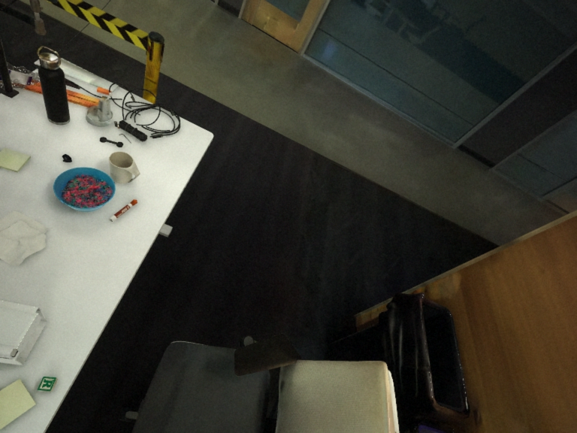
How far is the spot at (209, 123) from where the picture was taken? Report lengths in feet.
8.8

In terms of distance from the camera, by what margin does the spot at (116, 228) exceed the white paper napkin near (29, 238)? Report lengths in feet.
0.5

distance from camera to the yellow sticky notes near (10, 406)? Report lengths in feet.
2.3

